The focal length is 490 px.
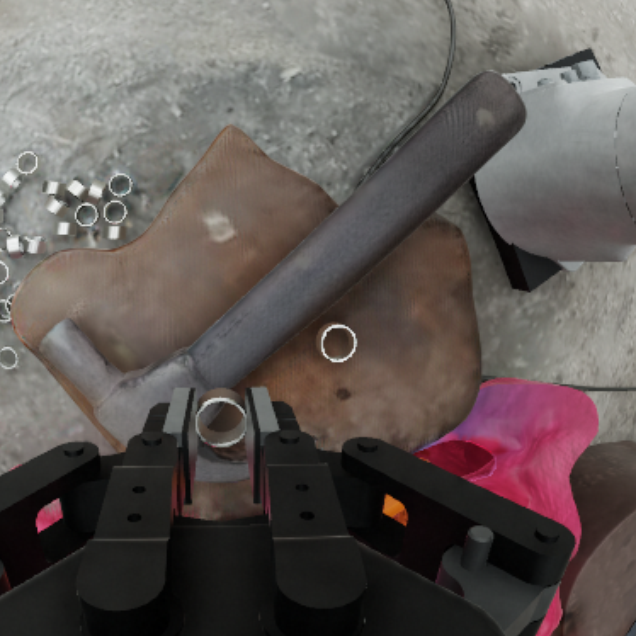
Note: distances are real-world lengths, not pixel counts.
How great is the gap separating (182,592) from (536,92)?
1.259 feet

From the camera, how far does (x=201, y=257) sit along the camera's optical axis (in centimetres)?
21.0

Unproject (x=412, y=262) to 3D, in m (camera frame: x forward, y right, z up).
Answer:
(0.240, 0.047, 0.027)

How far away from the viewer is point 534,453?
0.346 meters

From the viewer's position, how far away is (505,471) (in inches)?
13.52

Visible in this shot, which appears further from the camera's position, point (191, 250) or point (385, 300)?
point (385, 300)

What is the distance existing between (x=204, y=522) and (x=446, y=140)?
0.187 meters

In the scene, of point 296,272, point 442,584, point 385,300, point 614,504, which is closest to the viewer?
point 442,584

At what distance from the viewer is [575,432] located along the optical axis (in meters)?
0.342

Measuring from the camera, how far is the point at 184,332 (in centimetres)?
21.0

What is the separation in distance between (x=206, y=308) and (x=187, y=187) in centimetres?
5.6

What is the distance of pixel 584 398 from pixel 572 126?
19.7cm

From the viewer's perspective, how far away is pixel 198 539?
7.6cm

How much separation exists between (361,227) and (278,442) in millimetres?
116

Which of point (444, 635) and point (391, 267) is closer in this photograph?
point (444, 635)

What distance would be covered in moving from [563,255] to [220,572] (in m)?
0.401

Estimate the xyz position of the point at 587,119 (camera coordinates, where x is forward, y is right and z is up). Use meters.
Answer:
(0.276, 0.183, 0.131)

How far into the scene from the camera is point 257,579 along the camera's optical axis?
6.7cm

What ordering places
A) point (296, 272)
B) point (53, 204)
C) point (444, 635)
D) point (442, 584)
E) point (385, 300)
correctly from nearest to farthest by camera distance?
point (444, 635) → point (442, 584) → point (296, 272) → point (385, 300) → point (53, 204)

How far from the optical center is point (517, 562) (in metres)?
0.076

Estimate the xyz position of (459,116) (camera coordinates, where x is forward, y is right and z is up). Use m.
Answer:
(0.206, 0.067, 0.091)

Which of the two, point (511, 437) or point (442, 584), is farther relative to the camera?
point (511, 437)

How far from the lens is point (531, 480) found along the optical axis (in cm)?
33.8
